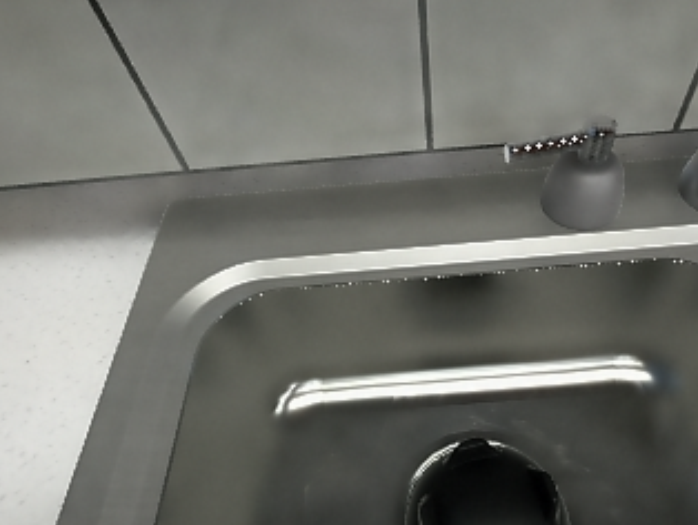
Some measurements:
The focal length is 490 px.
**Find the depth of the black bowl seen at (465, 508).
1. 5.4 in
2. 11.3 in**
2. 11.3 in

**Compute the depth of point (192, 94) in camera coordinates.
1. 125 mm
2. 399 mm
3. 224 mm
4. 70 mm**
2. 399 mm

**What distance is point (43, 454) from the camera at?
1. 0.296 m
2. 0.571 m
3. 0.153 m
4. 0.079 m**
1. 0.296 m

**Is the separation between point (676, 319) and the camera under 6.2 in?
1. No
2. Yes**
1. No

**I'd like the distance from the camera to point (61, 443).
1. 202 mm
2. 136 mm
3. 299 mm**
3. 299 mm

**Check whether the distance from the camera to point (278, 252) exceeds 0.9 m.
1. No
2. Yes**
1. No

